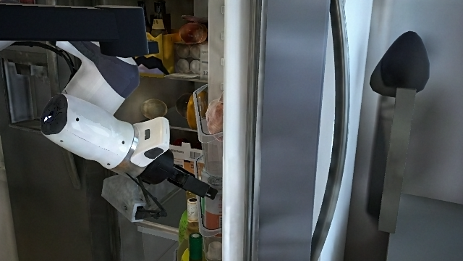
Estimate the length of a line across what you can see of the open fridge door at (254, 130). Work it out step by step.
Physical size ≈ 26.2 cm
Opposite edges: (197, 130), (348, 130)
Size in the image = 348 - 197 = 151 px
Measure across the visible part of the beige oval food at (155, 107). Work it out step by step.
Physical size ≈ 8.7 cm
Opposite edges: (141, 111), (166, 105)
Size in the image = √((166 - 141)² + (111 - 105)²) = 26 px
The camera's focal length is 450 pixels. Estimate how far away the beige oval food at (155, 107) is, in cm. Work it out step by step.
Depth = focal length × physical size / size in the image = 450 × 8.7 / 26 = 150.6 cm
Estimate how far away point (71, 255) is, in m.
1.54
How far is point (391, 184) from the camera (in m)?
1.39
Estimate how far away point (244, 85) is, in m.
0.73
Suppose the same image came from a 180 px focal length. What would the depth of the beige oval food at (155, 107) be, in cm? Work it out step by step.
Depth = focal length × physical size / size in the image = 180 × 8.7 / 26 = 60.2 cm
